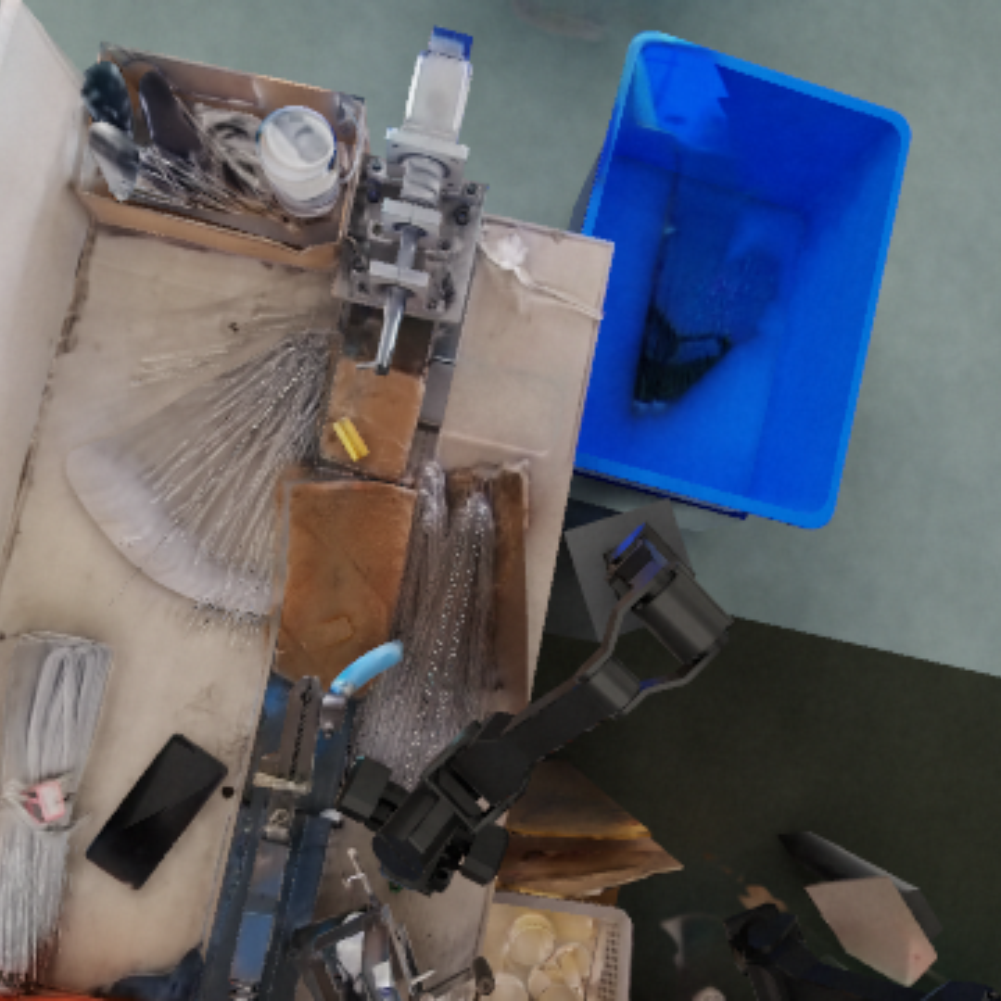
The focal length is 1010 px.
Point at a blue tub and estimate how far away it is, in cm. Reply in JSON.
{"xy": [749, 387], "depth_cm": 171.3}
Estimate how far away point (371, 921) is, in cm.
101.9
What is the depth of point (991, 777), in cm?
200.4
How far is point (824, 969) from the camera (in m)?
1.035
